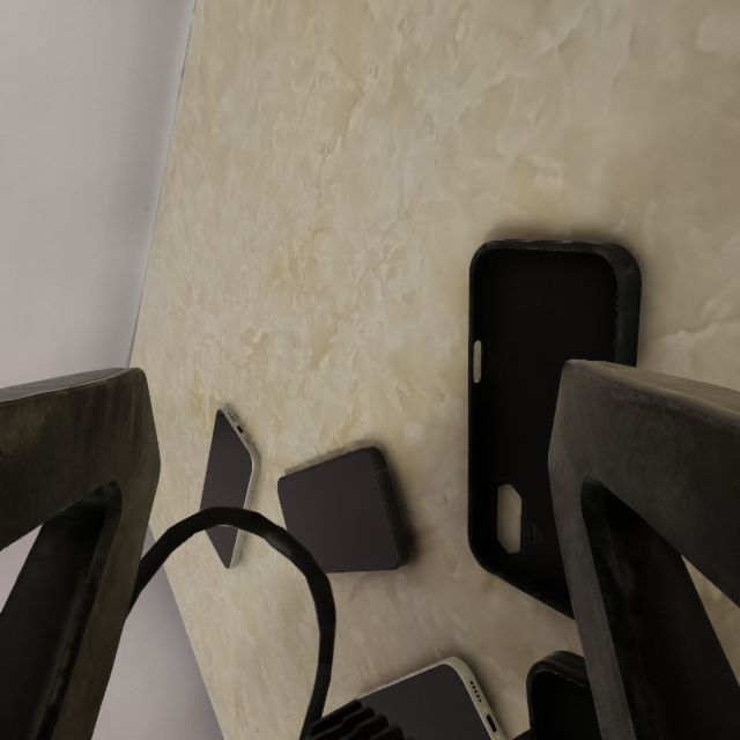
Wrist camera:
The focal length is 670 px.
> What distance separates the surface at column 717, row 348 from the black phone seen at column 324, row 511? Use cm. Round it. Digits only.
28
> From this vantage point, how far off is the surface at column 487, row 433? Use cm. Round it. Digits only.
31
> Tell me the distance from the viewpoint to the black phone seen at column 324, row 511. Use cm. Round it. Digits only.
44
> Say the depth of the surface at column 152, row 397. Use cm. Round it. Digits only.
76
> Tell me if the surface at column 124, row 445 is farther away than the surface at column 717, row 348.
No.
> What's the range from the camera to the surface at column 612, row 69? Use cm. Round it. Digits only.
24
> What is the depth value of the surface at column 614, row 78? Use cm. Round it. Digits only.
23
